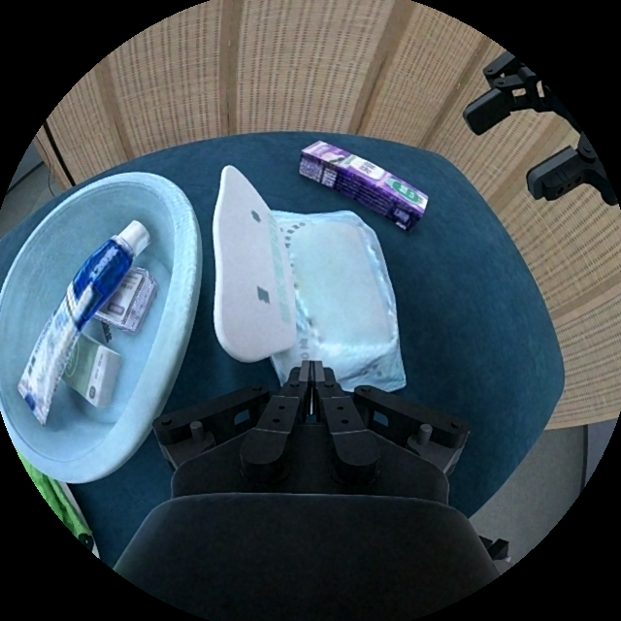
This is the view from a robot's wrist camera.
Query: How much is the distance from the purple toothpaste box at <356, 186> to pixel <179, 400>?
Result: Roughly 31.4 centimetres
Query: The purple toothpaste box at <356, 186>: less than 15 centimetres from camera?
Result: No
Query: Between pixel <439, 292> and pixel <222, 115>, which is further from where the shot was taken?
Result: Pixel <222, 115>
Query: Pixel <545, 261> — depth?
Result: Roughly 48.5 centimetres
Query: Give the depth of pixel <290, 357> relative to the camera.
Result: Roughly 15.2 centimetres
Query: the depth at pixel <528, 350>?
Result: Roughly 25.2 centimetres
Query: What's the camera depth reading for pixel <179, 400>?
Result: Roughly 15.8 centimetres
